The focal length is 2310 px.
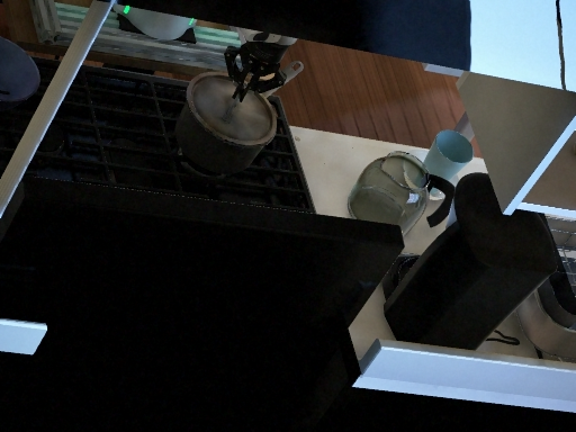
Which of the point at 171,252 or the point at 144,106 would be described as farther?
the point at 144,106

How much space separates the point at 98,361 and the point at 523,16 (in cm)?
109.6

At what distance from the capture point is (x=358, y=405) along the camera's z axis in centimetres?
449.2

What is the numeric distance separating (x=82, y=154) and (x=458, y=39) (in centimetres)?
102.9

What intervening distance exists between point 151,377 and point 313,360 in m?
0.317

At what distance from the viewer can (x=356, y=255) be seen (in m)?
4.225

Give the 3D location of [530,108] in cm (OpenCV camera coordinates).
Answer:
(42.6, -18.9, 406.5)

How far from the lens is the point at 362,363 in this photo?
4373 mm

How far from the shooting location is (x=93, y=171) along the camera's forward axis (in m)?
4.472

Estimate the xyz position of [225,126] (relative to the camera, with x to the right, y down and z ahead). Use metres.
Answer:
(-0.121, -0.173, 4.466)

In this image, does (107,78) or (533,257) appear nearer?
(533,257)

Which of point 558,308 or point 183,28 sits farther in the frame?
point 183,28

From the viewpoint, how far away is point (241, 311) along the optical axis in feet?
14.009

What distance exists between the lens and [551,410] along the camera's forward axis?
465.0cm

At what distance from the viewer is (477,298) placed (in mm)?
4352

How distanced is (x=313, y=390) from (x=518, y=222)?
537mm

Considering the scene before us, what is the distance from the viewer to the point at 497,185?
4.124 metres
